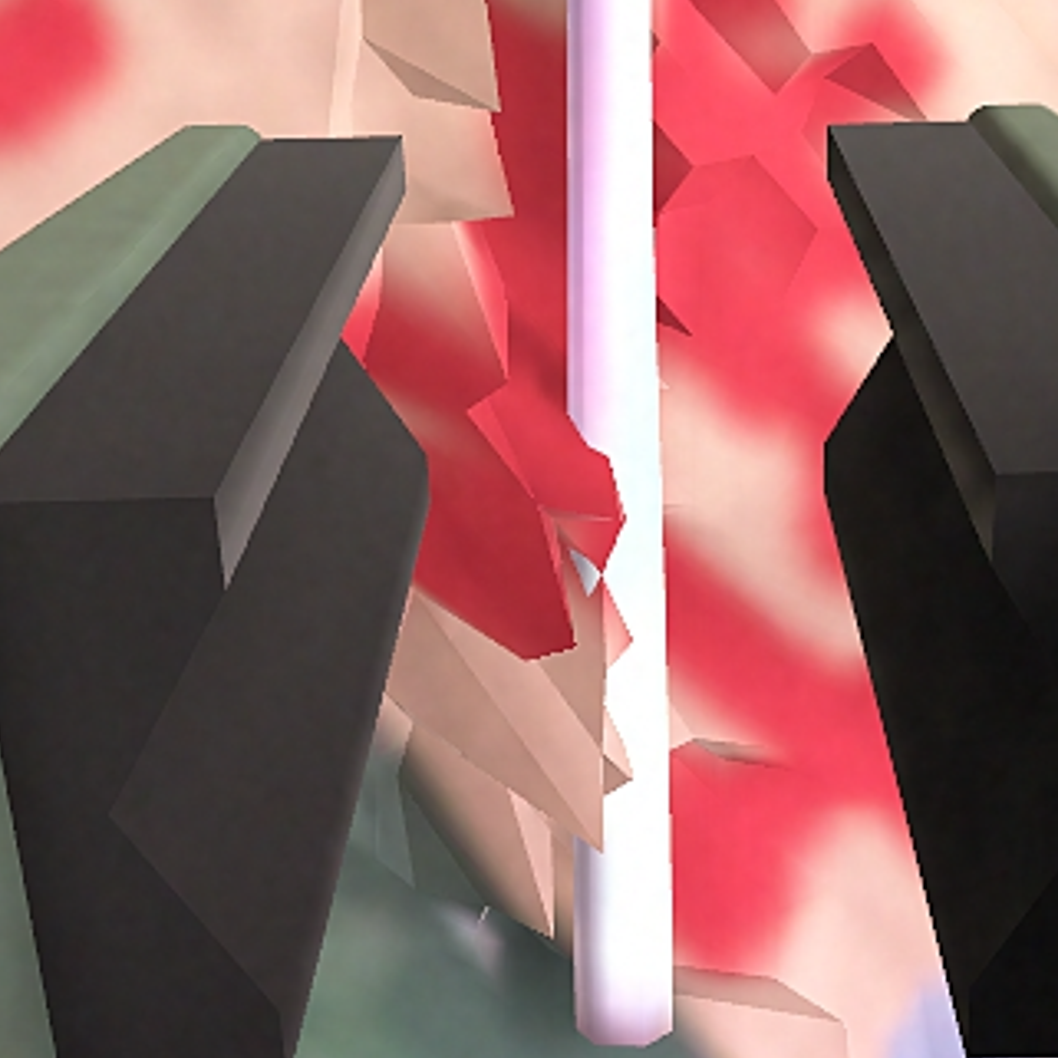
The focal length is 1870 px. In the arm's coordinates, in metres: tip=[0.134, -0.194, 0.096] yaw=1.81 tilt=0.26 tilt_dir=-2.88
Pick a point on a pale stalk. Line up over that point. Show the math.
Pale stalk: at (604, 324)
Going straight down, the gripper lands at: (628, 305)
Offset right in the picture ≈ -0.001 m
Offset up in the picture ≈ -0.002 m
Picture right, in the arm's axes = (cos(yaw), sin(yaw)) = (cos(1.81), sin(1.81)) = (-0.237, 0.972)
Picture up, in the arm's axes = (-sin(yaw), cos(yaw)) = (-0.972, -0.237)
Move = offset right * picture right + offset up * picture up = -0.001 * (-0.237, 0.972) + (-0.002) * (-0.972, -0.237) = (0.002, 0.000) m
Target = tip + move = (0.134, -0.194) + (0.002, 0.000) = (0.136, -0.194) m
Distance to move = sqrt(0.002^2 + 0.000^2) = 0.002 m
Already lined up (within 0.02 m)? 0.002 < 0.02, so yes
